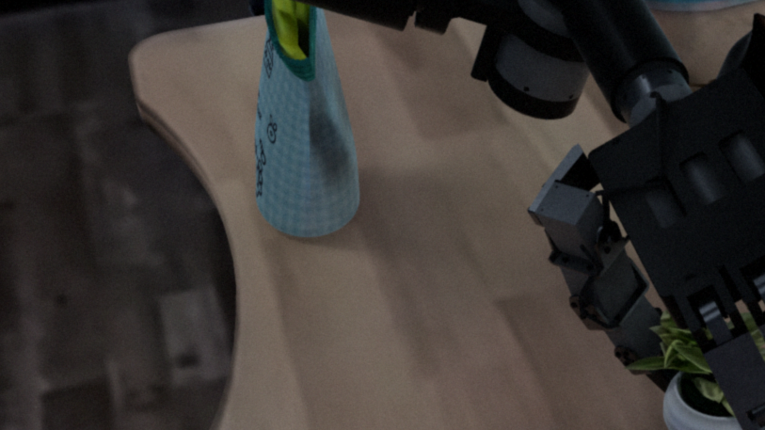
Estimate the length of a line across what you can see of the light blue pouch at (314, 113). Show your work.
Actual size: about 7.3 cm
Edge pixels: (255, 115), (348, 113)
Size in pixels = sqrt((348 - 255)^2 + (115 - 113)^2) = 93 px
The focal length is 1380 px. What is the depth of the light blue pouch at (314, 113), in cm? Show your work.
Distance = focal length * actual size / size in pixels = 1380 * 7.3 / 93 = 108.3 cm
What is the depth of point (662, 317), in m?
0.839
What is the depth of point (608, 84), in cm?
82.1
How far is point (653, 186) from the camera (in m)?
0.769
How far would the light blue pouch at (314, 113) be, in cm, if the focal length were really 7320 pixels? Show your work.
Distance = focal length * actual size / size in pixels = 7320 * 7.3 / 93 = 574.6 cm
